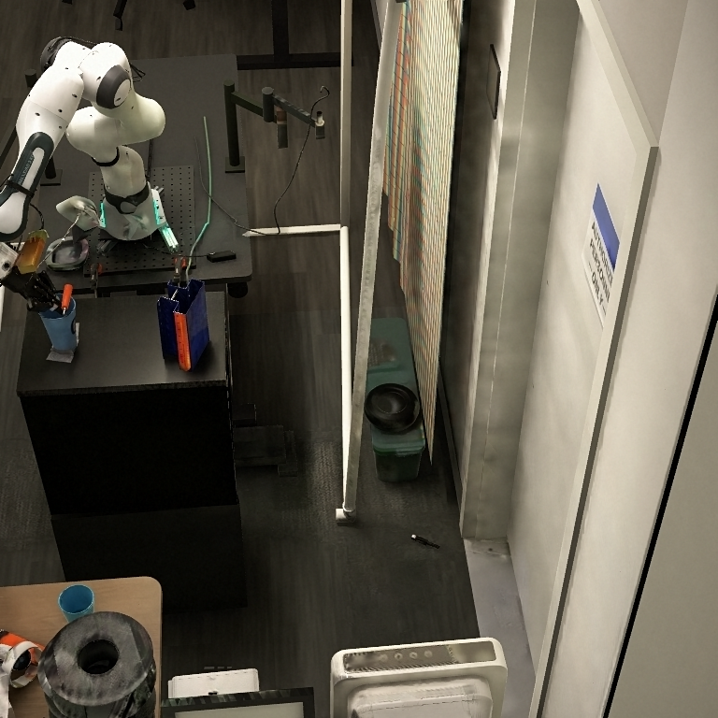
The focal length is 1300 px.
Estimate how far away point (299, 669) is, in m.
3.665
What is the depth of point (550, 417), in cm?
324.3
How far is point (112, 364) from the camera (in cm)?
315.4
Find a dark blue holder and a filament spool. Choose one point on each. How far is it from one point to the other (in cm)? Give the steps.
Dark blue holder: at (174, 323), depth ≈ 309.0 cm
Filament spool: at (91, 638), depth ≈ 242.0 cm
Difference across the image ≈ 60.7 cm
Depth difference = 309.0 − 242.0 = 67.0 cm
Distance = √(difference across the image² + depth difference²) = √(60.7² + 67.0²) = 90.4 cm
